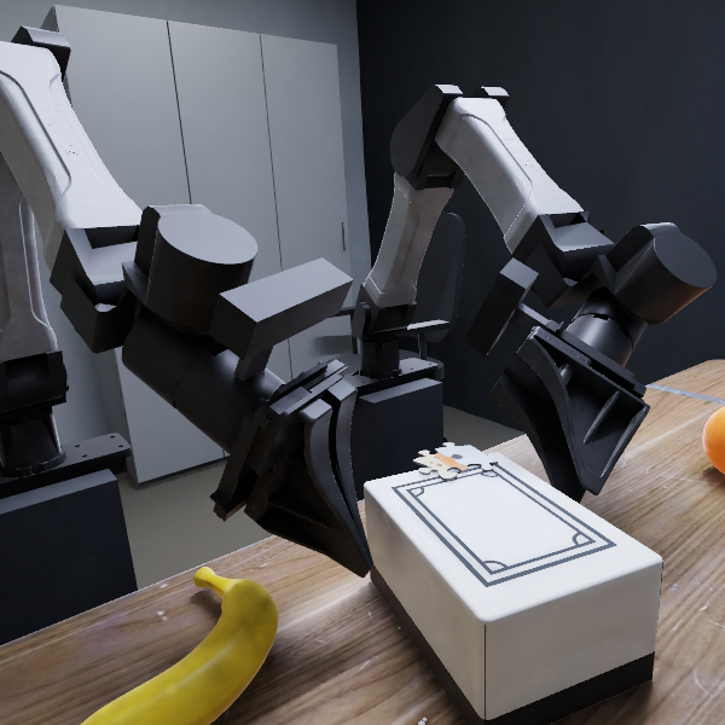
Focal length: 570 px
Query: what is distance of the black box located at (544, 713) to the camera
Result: The range from the camera to the black box located at (544, 713) is 30.0 cm.
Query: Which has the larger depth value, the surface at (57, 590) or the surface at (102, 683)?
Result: Ranking the surface at (57, 590) and the surface at (102, 683) by depth, the farther comes out as the surface at (57, 590).
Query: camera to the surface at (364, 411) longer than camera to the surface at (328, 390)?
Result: yep
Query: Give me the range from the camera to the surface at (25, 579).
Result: The distance from the camera to the surface at (25, 579) is 60.1 cm.
